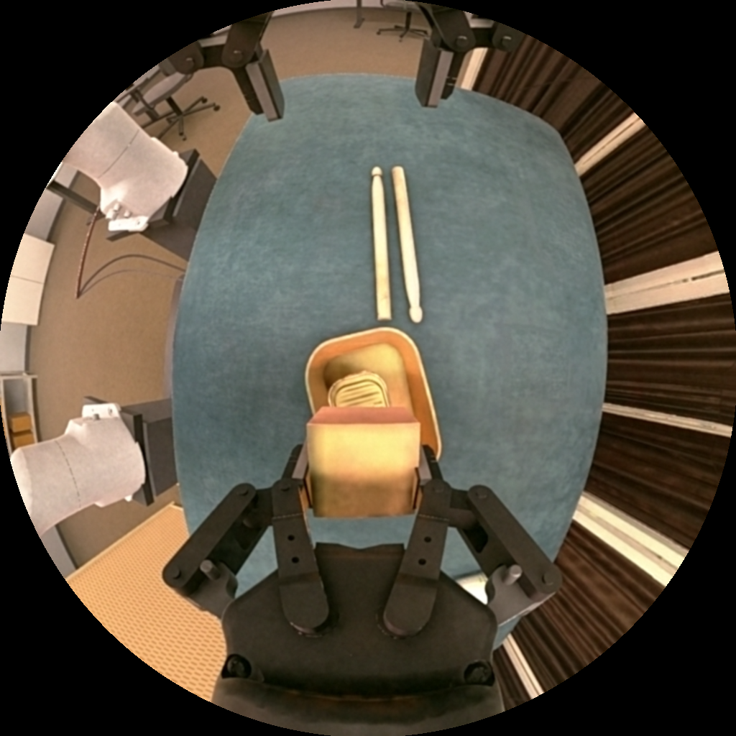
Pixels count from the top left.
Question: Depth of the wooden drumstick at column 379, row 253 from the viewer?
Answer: 28.6 centimeters.

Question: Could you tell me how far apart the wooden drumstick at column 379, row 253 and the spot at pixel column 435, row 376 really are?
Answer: 16.4 centimeters.

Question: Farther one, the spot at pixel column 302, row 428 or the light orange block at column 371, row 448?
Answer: The spot at pixel column 302, row 428.

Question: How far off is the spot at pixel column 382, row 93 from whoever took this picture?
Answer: 29.7 centimeters.

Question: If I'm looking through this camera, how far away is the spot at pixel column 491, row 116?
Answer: 29.9 centimeters.

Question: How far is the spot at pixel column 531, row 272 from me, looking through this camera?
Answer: 30.3 centimeters.

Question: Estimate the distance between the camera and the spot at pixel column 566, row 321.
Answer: 30.4 centimeters.

